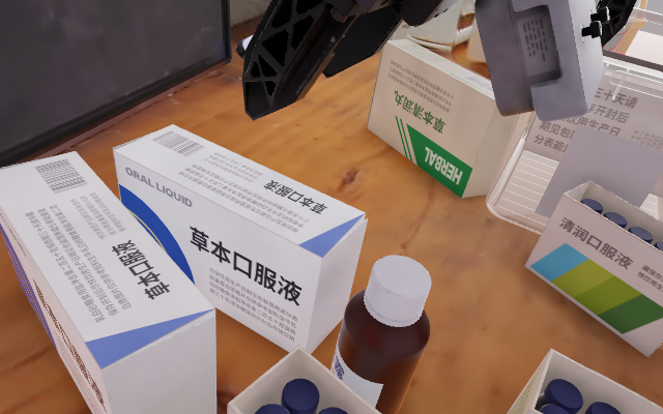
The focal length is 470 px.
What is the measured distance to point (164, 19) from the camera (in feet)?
1.651

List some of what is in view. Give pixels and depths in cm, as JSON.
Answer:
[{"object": "white box", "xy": [86, 292], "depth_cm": 19.5}]

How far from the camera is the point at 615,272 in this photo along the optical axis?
324 mm

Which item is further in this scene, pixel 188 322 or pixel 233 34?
pixel 233 34

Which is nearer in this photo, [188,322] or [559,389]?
[188,322]

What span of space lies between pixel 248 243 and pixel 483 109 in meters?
0.251

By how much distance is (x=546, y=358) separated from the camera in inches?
8.66

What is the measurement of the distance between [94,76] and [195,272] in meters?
0.253

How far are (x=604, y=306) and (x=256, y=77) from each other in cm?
29.7

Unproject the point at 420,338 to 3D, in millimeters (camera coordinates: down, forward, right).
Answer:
(62, 221, 41)

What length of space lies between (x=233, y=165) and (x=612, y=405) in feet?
0.761

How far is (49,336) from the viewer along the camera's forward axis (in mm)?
271

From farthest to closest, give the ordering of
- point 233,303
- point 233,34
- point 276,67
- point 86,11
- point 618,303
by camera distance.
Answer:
point 233,34, point 86,11, point 618,303, point 233,303, point 276,67

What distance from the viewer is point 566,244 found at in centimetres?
34.8

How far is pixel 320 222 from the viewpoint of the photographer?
0.254 m

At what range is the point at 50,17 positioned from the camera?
380 mm

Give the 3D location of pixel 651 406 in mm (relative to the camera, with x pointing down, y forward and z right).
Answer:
(87, 206, 139)

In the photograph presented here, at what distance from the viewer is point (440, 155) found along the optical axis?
1.499 feet
